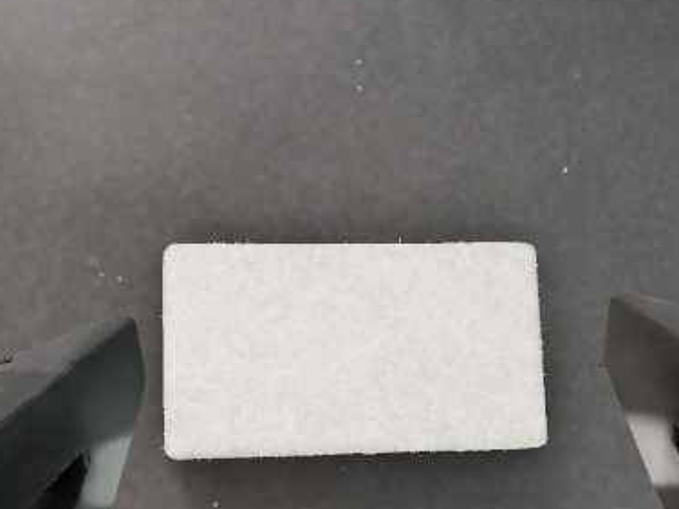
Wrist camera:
What's the distance to the spot at pixel x=589, y=289 from the camera position?
13.8 in.

I'd like the distance from the camera to the white sponge at x=409, y=307.
12.1 in.

Find the distance between the spot at pixel x=481, y=40 and the camera.
14.1 in.

distance from camera to the spot at pixel x=183, y=116?
13.2 in.

